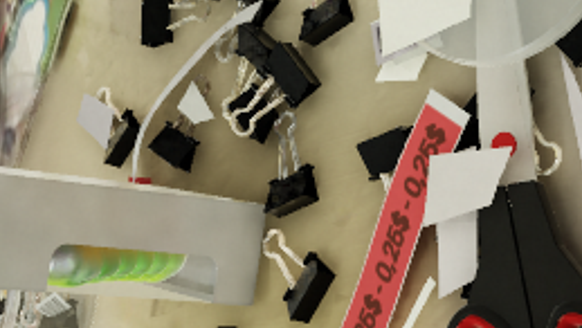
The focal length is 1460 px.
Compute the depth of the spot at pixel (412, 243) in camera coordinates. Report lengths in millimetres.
562mm
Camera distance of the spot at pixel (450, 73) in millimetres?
570mm
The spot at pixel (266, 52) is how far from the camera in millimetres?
638mm
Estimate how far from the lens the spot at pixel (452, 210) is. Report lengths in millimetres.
536mm
